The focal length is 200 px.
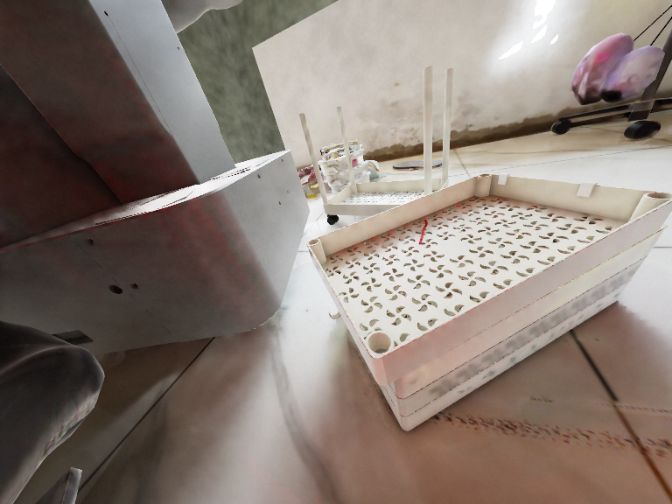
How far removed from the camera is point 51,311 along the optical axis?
27.1 centimetres

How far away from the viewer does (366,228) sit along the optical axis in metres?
0.307

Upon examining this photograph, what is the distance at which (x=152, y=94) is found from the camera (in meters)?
0.295

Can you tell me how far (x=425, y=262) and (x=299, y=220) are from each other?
361 millimetres

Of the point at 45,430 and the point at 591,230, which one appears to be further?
the point at 591,230

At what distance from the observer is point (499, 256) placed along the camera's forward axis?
0.718 ft

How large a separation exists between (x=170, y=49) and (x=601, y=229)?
66.2 cm

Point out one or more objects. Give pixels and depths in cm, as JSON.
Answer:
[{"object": "white bottom tray", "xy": [347, 196], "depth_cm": 74.2}, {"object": "stacked tray", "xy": [434, 367], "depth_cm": 15.9}, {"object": "white perforated tray", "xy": [581, 199], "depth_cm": 24.5}]

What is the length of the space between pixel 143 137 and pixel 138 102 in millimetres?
46

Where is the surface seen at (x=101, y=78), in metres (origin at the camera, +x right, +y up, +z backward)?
(-0.306, 0.227, -0.266)

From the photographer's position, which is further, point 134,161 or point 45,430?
point 134,161

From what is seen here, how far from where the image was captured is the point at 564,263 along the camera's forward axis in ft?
0.519

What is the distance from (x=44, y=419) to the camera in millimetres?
142

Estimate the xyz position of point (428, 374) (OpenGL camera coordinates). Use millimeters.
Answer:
(72, -96, -160)

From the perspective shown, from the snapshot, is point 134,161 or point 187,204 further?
point 134,161

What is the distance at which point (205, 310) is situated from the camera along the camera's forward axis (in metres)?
0.270

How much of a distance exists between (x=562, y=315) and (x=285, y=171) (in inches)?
20.48

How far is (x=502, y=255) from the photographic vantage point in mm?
220
